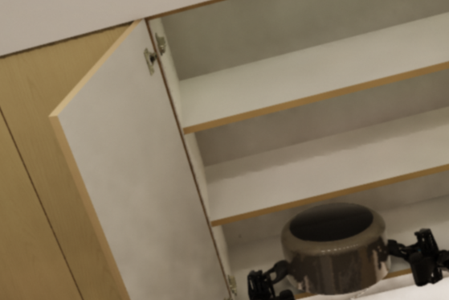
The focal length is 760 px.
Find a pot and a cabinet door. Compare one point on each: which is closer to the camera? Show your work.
Pot: at (341, 261), depth: about 201.6 cm
Cabinet door: at (153, 168), depth: about 172.0 cm
Depths: 172.0 < 201.6
Closer to the camera: cabinet door
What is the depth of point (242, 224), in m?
2.41
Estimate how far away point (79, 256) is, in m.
2.04
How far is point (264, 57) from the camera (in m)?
2.13
